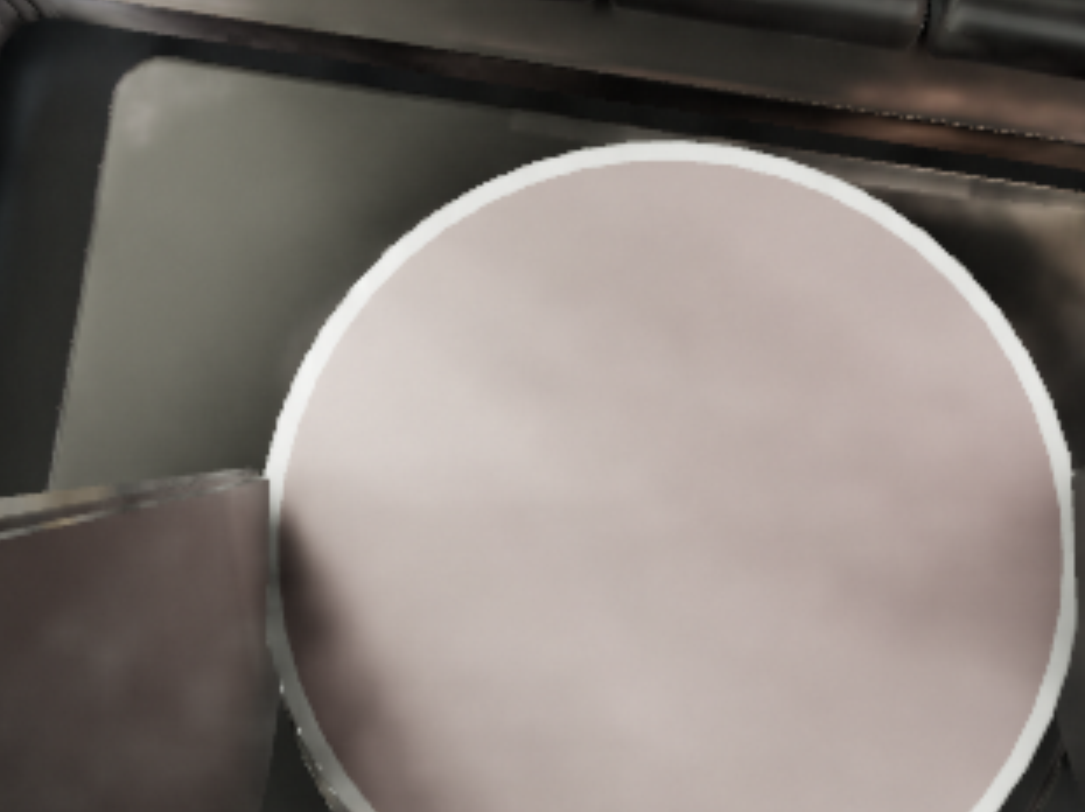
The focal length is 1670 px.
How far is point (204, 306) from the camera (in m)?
0.12
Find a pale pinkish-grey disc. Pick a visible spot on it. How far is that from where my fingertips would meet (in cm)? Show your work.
Where the fingertips would meet: at (650, 529), depth ≈ 10.9 cm
Pale pinkish-grey disc: at (722, 554), depth ≈ 10.1 cm
Forward = object depth - fingertip depth = 10.1 - 10.9 = -0.8 cm
Right of the fingertips ≈ 0.4 cm
Down from the fingertips ≈ 0.1 cm
Distance = √(forward² + right² + down²) = √((-0.8)² + 0.4² + 0.1²) = 0.9 cm
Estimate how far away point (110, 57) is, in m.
0.12
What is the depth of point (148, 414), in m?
0.12
